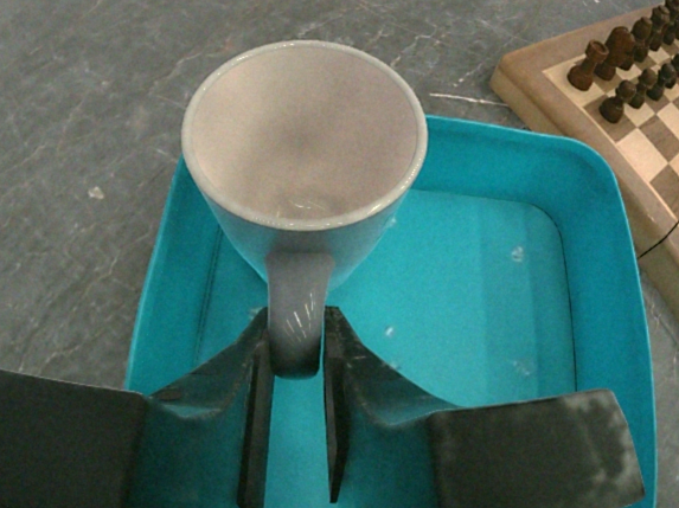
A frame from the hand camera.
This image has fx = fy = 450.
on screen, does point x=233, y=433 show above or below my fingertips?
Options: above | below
below
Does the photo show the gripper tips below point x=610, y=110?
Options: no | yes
yes
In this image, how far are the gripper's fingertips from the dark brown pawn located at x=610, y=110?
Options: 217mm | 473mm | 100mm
217mm
